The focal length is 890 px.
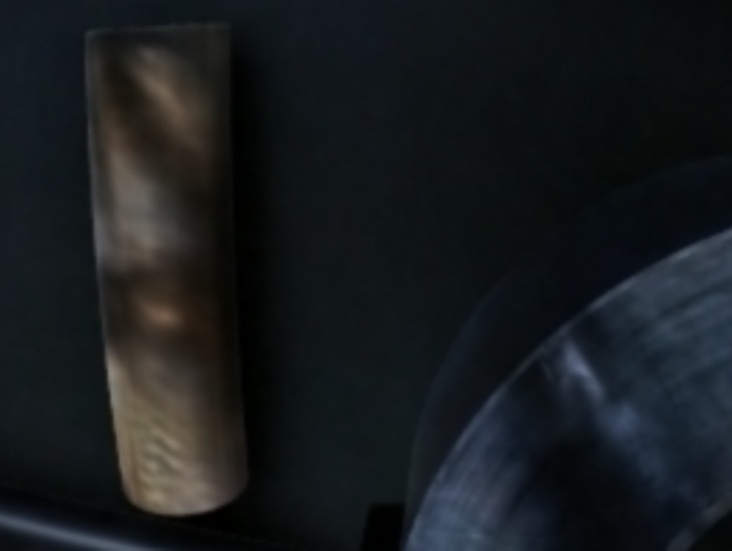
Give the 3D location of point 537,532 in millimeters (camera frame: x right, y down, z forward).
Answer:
(26, 39, 128)

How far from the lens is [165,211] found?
0.194 m

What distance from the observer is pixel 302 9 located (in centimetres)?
21.1

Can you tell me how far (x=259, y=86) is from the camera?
21.7cm

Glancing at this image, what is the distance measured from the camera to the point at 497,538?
12.9cm

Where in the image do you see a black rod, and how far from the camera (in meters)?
[9,524], 0.235 meters

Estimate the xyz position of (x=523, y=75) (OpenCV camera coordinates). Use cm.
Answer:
(3.7, -4.8, 20.8)

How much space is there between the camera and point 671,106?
0.205 metres

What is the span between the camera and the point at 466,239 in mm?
220

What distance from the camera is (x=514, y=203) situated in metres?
0.216

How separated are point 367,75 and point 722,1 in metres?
0.088

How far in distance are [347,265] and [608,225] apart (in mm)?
95

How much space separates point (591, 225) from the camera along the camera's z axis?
148 mm

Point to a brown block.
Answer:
(163, 83)
